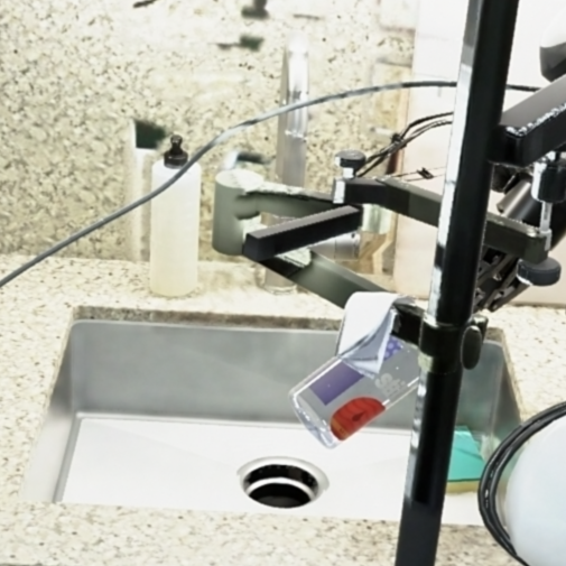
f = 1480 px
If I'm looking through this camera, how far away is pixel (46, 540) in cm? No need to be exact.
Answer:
137
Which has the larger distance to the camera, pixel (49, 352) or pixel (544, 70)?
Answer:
pixel (49, 352)
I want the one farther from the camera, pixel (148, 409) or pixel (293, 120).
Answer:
pixel (148, 409)
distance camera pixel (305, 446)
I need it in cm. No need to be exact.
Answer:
180
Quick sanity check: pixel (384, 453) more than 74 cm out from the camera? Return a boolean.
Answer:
true
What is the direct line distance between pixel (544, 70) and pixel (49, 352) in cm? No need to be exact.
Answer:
64
